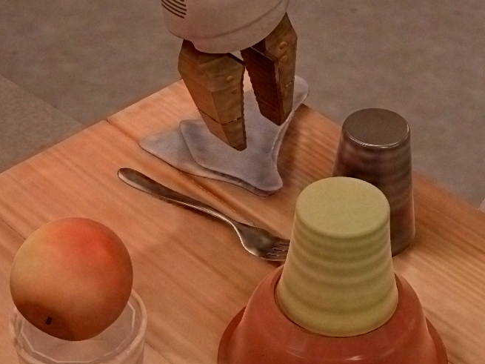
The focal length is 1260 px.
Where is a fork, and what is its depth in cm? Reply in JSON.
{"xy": [259, 247], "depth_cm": 99.3}
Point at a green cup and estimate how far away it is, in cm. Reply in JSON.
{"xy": [322, 298], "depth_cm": 81.5}
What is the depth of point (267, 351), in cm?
84.5
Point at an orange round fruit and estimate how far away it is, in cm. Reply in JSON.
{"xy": [81, 299], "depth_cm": 72.3}
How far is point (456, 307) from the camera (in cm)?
94.2
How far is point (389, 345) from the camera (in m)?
0.835
